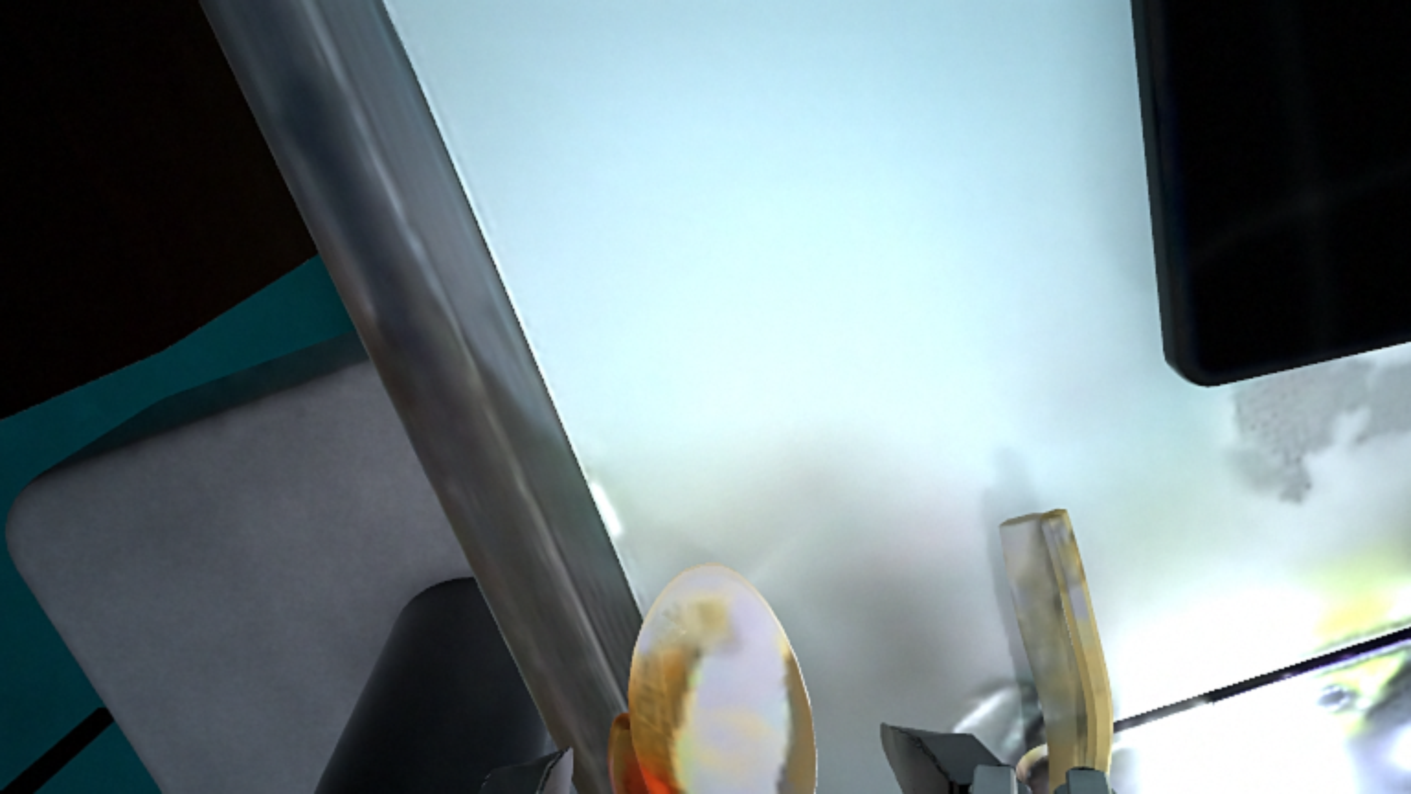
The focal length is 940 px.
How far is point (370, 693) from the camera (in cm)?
59.7
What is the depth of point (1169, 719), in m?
0.26
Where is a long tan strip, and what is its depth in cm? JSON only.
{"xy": [1075, 671], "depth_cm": 24.7}
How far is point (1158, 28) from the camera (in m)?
0.19
